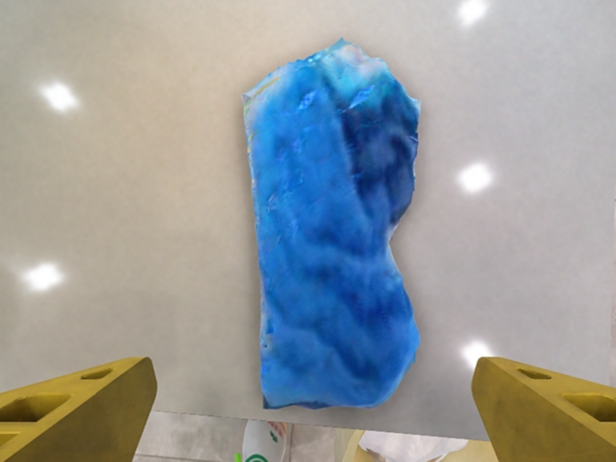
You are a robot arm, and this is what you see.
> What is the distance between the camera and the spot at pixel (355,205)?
13.7 cm
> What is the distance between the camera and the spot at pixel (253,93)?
15.2 cm
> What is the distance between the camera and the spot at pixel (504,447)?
7.9 cm
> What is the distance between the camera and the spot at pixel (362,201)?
13.8 cm
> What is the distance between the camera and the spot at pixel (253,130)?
15.0 cm
